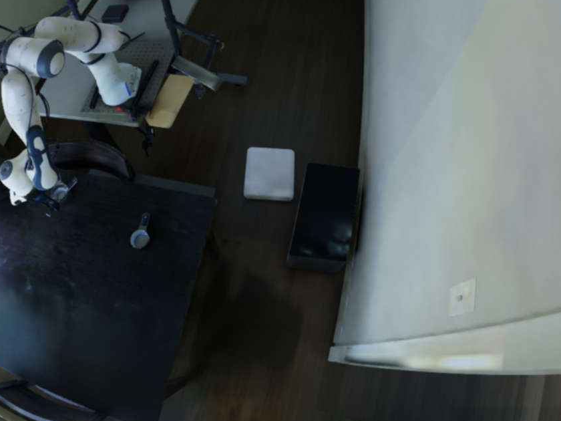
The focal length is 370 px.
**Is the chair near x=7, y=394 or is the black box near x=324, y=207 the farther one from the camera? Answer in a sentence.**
I think the black box.

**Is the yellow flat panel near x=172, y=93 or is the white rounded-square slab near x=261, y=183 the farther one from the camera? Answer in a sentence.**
I think the white rounded-square slab.

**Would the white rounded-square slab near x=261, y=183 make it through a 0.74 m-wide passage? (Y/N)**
Y

